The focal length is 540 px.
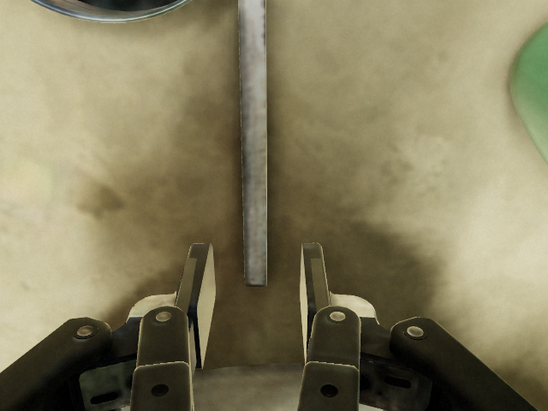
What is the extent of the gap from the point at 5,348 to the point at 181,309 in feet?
0.438

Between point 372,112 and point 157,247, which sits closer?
point 372,112

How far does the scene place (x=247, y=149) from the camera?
0.624 ft

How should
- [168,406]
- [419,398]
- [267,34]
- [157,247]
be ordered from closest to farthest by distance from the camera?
[168,406], [419,398], [267,34], [157,247]

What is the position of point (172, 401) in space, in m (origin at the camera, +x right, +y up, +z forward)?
(-0.020, -0.038, 0.106)

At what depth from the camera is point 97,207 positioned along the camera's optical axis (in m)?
0.207

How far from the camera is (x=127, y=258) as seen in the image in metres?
0.216

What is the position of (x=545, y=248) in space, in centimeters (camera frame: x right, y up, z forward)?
(10.7, -1.7, 21.4)

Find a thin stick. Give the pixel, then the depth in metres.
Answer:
[249, 89], 0.182 metres

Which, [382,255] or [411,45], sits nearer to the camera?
[411,45]

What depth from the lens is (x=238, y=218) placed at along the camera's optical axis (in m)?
0.209

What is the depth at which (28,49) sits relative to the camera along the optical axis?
0.601 feet

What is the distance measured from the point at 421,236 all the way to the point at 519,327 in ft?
0.207

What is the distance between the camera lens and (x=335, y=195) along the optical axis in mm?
205

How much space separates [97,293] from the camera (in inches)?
8.78

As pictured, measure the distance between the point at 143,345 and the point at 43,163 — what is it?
0.103m

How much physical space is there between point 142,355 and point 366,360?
0.175 feet

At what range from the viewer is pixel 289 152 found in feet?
0.650
